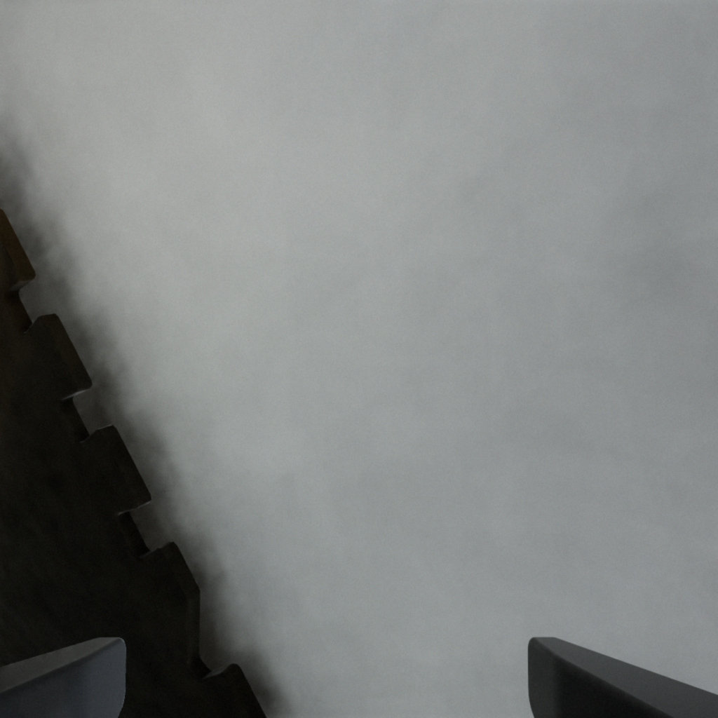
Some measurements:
Does the surface at (205,646) lie farther from the camera than the surface at (448,402)? True or false? -> true
I want to know how far the surface at (245,99) is from the camera. (in cm) Just the number. -> 20.8
How far away does the surface at (658,141) sit from the point where this was shot? (in cm) Just the number. -> 13.5
Need depth of the surface at (583,296) from the camera. (in cm) Just the number. -> 15.2
